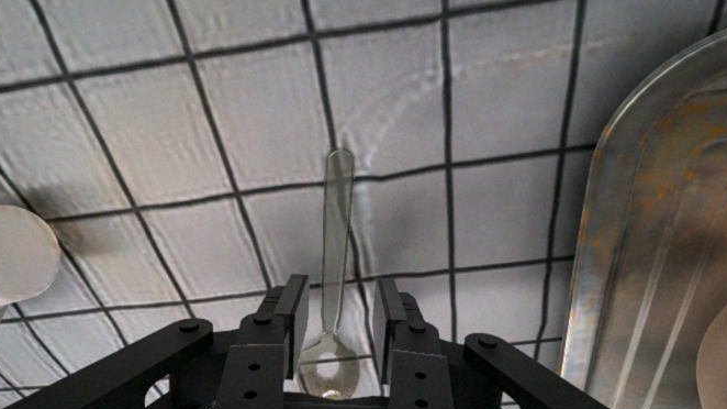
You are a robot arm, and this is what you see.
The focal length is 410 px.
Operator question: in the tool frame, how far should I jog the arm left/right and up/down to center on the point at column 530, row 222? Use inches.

You'd move 2.8 in right and 1.2 in up.

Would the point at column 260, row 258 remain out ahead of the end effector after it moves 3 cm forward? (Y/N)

N.

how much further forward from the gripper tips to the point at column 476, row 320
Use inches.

0.9 in forward.

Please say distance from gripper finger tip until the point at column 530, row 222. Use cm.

Looks like 7.8 cm.

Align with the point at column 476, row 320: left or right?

It's right for the point at column 476, row 320.

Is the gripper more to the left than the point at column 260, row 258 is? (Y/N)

N.

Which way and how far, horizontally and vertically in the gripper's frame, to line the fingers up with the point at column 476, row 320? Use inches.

Go 2.3 in right and 0.7 in down.

